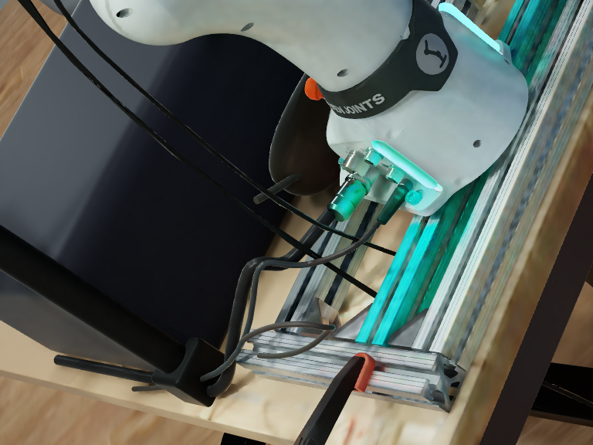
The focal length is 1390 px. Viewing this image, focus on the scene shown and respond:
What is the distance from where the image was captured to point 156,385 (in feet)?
4.856

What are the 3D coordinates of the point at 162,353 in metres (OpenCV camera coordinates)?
(-0.134, 0.131, 1.390)

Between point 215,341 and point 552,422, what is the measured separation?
81.6 centimetres

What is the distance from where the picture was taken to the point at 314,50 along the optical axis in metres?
1.141

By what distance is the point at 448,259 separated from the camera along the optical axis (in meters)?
1.254

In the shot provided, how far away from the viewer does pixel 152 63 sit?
144.3cm

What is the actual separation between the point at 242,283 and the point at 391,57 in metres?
0.266

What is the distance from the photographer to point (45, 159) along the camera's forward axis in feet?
4.960

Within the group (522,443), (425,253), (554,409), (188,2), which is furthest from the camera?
(522,443)

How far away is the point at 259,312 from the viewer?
1.441m

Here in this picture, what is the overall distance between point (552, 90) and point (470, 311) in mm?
217

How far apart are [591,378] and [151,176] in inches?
29.81

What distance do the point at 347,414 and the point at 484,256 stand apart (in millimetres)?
198

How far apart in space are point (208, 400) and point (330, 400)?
264mm

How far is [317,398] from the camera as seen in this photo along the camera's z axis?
1294 mm

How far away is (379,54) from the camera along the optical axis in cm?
115.0

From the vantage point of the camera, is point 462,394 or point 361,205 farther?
point 361,205

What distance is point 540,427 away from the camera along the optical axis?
209.5 cm

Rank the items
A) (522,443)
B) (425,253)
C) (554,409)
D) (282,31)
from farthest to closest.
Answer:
(522,443)
(554,409)
(425,253)
(282,31)

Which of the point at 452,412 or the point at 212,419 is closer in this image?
the point at 452,412

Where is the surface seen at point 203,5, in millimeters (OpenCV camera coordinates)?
(-71, -166, 1061)

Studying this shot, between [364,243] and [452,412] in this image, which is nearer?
[452,412]

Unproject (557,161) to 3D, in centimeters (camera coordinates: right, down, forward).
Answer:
(23.0, -5.4, 122.7)
